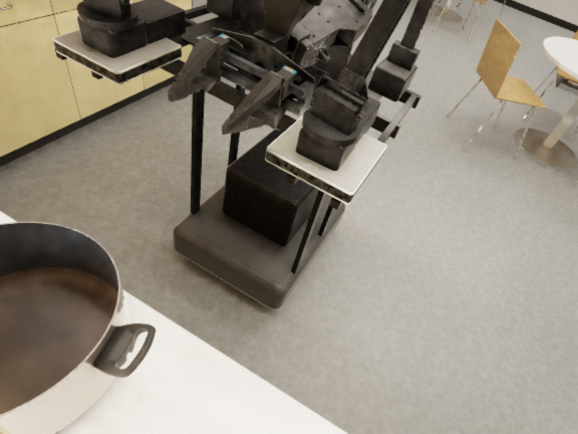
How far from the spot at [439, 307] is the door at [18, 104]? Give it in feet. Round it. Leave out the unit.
7
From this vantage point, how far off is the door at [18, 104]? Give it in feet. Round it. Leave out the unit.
6
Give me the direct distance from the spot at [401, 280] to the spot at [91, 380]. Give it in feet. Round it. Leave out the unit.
5
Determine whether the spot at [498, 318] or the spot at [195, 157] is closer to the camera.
spot at [195, 157]
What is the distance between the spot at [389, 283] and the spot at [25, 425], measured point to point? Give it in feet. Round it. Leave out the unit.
5
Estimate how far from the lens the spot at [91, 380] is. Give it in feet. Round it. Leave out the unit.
2
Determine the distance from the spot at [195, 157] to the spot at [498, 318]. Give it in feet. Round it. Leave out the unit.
5
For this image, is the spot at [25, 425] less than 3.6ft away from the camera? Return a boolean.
True
